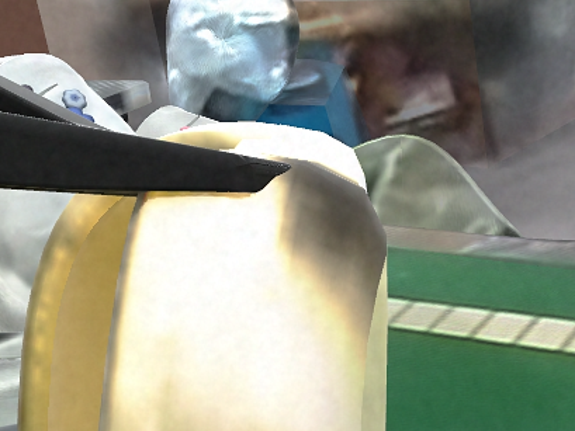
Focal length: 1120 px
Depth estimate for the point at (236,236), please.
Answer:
About 10.3 cm
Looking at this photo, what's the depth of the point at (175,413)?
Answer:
About 9.3 cm
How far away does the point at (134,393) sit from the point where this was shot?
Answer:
About 9.4 cm
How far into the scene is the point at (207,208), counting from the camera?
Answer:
About 10.6 cm
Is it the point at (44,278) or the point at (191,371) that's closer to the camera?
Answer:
The point at (191,371)
